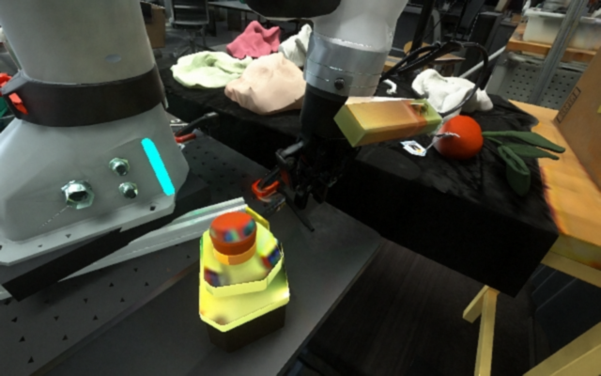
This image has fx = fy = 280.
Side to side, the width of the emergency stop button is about 7.9 cm.
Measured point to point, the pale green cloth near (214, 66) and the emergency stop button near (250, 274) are 67.9 cm apart.
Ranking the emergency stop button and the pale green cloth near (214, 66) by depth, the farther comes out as the pale green cloth.
